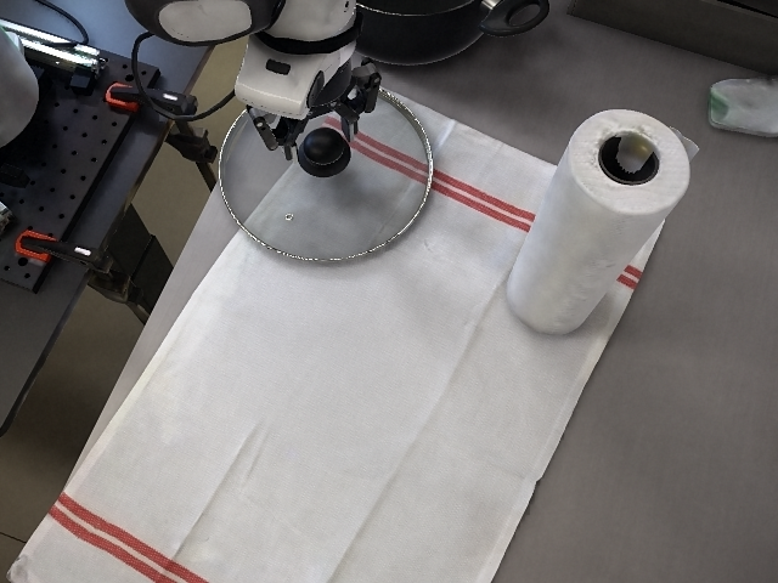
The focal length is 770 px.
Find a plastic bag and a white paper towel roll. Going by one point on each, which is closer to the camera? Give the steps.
Plastic bag: pixel (744, 107), depth ≈ 91.7 cm
White paper towel roll: pixel (596, 175), depth ≈ 57.4 cm
Comparison: 57.4 < 91.7
Closer: white paper towel roll
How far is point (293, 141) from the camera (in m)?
0.807
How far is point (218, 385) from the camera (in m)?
0.807
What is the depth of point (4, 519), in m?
1.607
